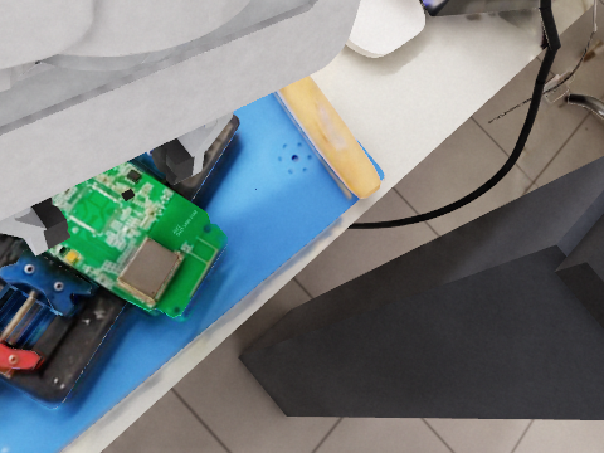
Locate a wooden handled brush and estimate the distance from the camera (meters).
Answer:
(324, 112), 0.308 meters

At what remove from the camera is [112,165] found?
0.625 ft

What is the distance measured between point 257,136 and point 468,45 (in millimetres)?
170

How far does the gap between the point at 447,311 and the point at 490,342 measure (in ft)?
0.135

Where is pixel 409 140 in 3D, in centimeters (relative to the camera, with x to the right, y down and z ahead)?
(6.4, -5.1, 35.3)

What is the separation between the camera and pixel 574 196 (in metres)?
0.433

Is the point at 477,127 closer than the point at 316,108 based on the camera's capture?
No

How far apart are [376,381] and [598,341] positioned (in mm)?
330

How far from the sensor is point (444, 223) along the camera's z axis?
4.310ft

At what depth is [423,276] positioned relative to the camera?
21.99 inches

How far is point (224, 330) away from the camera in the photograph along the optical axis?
28.0 centimetres

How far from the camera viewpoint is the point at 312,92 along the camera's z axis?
0.308 meters

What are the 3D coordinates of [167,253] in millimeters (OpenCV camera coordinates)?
(-60, 12, 256)

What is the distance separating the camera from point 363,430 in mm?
1118

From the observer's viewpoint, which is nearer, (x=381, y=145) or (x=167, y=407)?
(x=381, y=145)

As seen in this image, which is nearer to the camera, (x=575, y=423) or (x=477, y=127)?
(x=575, y=423)

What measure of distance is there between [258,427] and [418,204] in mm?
587

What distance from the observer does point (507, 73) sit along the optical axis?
398 millimetres
